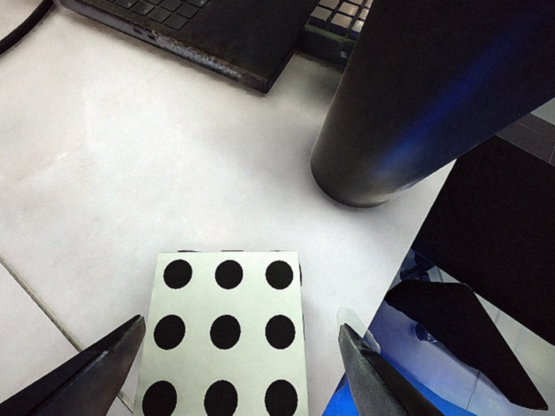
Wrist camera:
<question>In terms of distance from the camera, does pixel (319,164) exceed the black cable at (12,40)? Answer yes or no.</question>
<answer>no</answer>
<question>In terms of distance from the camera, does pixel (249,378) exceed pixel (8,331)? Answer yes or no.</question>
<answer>no</answer>
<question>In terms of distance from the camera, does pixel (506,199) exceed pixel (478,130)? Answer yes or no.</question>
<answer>yes</answer>
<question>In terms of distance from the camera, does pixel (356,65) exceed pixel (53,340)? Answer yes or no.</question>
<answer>no</answer>
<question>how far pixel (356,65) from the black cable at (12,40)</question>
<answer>0.312 meters</answer>
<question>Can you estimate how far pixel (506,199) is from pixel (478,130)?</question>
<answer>0.632 meters</answer>
